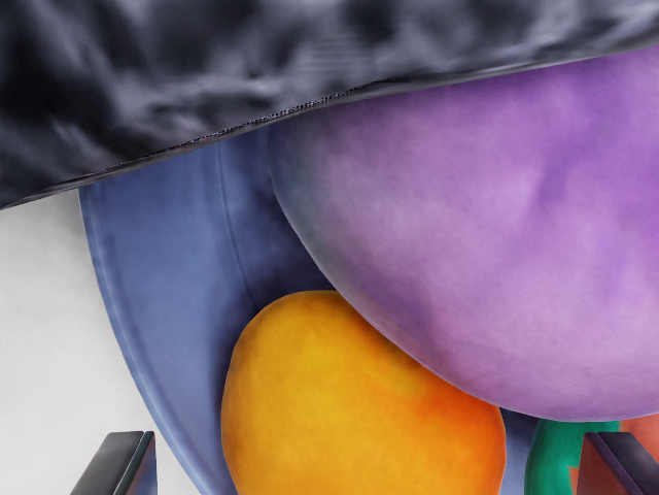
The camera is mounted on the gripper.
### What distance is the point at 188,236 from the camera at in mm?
~127 millimeters

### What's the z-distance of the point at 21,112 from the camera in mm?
~66 millimeters

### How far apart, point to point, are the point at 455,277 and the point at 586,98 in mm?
~25 millimeters

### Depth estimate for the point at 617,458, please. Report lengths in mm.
~89 millimeters

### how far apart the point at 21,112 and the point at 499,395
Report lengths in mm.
~69 millimeters

